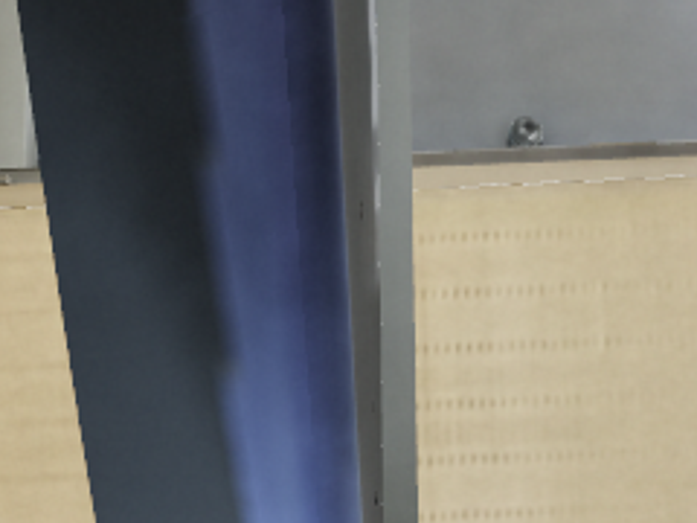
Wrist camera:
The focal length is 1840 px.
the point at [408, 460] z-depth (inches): 4.2
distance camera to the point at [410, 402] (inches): 4.2
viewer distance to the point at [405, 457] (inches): 4.2
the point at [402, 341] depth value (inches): 4.2
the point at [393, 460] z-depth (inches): 4.2
